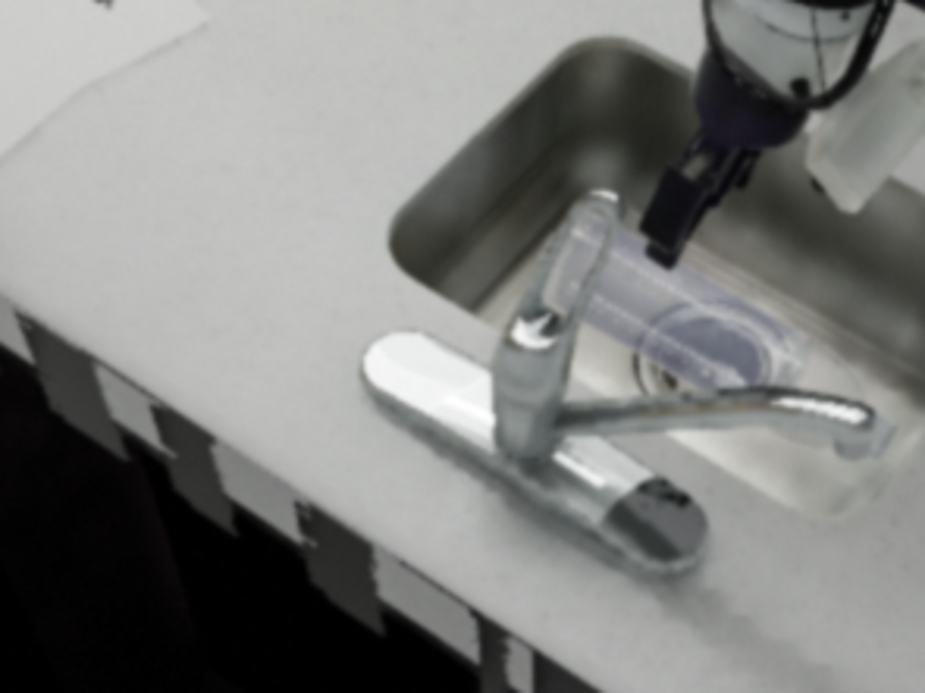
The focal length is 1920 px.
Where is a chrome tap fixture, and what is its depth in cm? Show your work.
Pixel: (534, 396)
Endpoints: (514, 419), (588, 191)
Apparent size = √((588 - 514)² + (419 - 191)²) = 240 px
True size ≈ 13.9 cm
Depth = focal length · true size / apparent size = 1920 · 13.9 / 240 = 111.2 cm
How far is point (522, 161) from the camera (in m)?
1.433
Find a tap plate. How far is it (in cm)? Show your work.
Pixel: (656, 522)
Endpoints: (370, 343), (702, 554)
Apparent size = √((702 - 370)² + (554 - 343)²) = 393 px
True size ≈ 25.6 cm
Depth = focal length · true size / apparent size = 1920 · 25.6 / 393 = 125.1 cm
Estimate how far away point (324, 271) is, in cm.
126.8
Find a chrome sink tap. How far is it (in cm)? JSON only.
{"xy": [528, 440], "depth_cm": 114.9}
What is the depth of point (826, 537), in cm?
116.6
